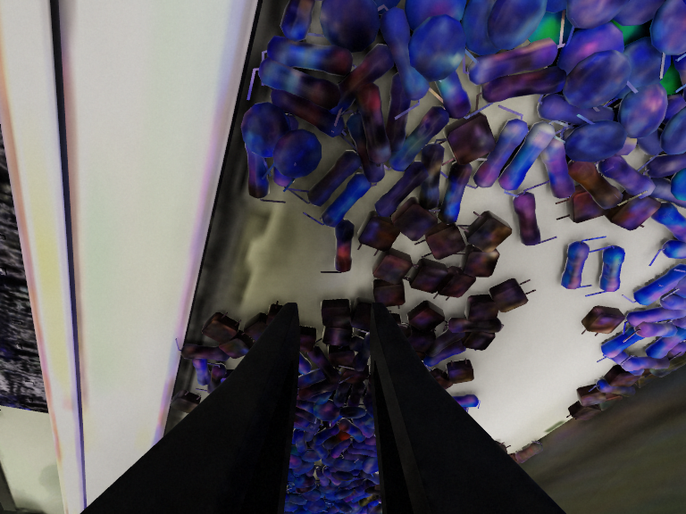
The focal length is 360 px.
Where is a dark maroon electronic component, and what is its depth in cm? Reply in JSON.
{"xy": [400, 263], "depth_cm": 10.8}
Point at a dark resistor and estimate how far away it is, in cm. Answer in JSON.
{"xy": [345, 244], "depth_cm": 10.2}
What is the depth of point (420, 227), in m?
0.10
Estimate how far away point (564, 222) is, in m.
0.10
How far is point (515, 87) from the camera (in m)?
0.08
